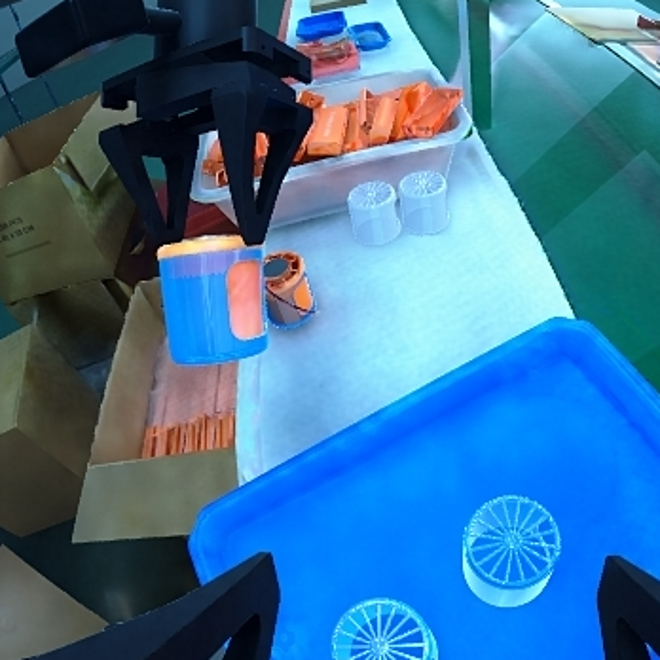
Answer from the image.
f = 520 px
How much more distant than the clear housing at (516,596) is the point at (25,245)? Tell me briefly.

Around 100.0 centimeters, I think.

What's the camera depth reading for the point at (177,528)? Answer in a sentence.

I'd estimate 76.0 centimeters.

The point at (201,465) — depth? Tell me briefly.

Maybe 83.9 centimeters.

